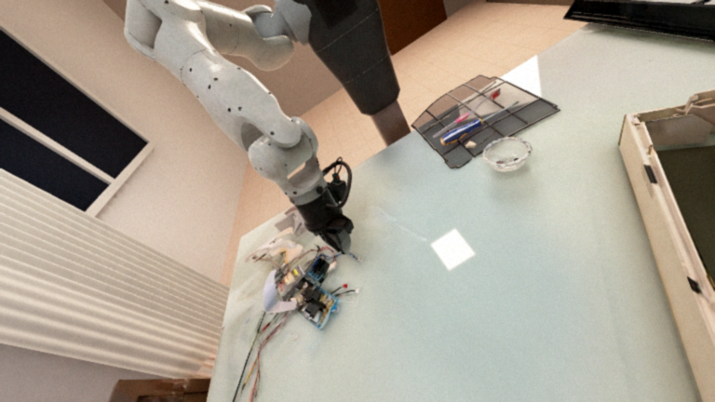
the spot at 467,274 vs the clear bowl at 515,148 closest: The spot at 467,274
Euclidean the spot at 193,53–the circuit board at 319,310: 50.0 centimetres
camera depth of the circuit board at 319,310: 52.5 centimetres
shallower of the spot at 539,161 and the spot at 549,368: The spot at 549,368
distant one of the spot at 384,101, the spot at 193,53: The spot at 384,101
